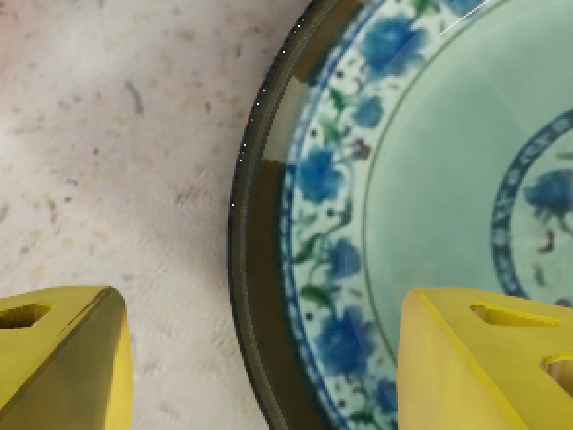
The spot at pixel column 174, row 277: more than 40 cm from the lens or not? Reply YES or NO. NO
For the spot at pixel column 566, row 49 and the spot at pixel column 137, row 72, whose distance to the camera is larger? spot at pixel column 137, row 72
In three-dimensional space, how far apart are the spot at pixel column 174, row 277 and the spot at pixel column 137, row 72 (centimetres)? No need to be exact. Number only. 5
What distance is the spot at pixel column 414, row 69 from the camera at (centimetres)? No need to be exact. Number only. 17
What depth would a depth sensor at the camera report for the spot at pixel column 279, row 304 (centimetres)? No need to be exact. Number only. 17
Give me the range from the camera to the spot at pixel column 184, row 281. Answer in centimetres. No need to be exact. Number only. 19
